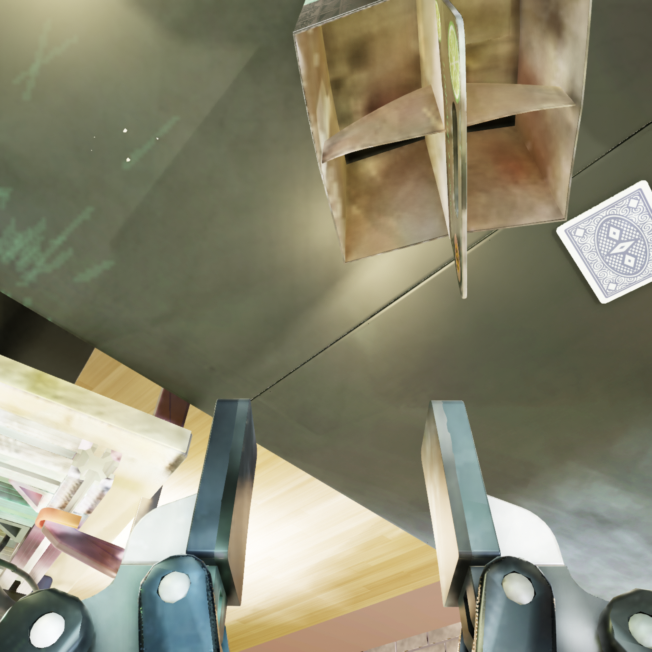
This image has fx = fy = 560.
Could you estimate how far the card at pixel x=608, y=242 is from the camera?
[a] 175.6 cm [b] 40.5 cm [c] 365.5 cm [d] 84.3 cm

b

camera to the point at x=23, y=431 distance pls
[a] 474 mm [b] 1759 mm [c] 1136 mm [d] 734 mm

a

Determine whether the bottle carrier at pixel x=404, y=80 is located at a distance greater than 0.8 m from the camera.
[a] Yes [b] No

b

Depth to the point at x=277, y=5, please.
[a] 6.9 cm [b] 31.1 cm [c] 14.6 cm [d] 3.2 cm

b

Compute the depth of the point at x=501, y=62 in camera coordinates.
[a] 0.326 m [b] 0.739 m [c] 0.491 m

a

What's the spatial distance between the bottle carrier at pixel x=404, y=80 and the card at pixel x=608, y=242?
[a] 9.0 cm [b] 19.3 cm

b

